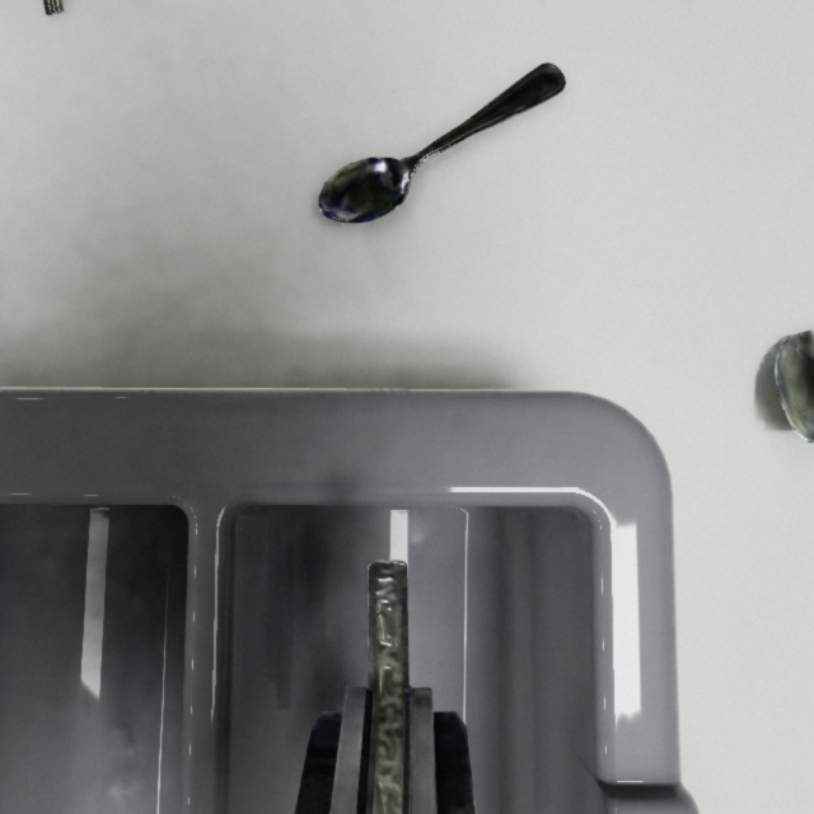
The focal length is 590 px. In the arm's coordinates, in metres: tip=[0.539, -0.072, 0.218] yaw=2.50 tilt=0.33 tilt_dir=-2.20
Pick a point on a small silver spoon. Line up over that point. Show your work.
Small silver spoon: pixel (373, 197)
Spot straight below the gripper: (399, 592)
Offset right in the image ≈ -0.012 m
Offset up in the image ≈ 0.187 m
Image right, in the arm's axes = (cos(yaw), sin(yaw)) = (cos(2.50), sin(2.50)) = (-0.801, 0.598)
Image up, in the arm's axes = (-sin(yaw), cos(yaw)) = (-0.598, -0.801)
Move = offset right × image right + offset up × image up = -0.012 × (-0.801, 0.598) + 0.187 × (-0.598, -0.801) = (-0.102, -0.157) m
Goal = tip + move = (0.539, -0.072) + (-0.102, -0.157) = (0.437, -0.229) m
Length of the move = √((-0.102)² + (-0.157)²) = 0.187 m
Lined up to begin with (within 0.02 m)? 0.187 ≥ 0.02, so no
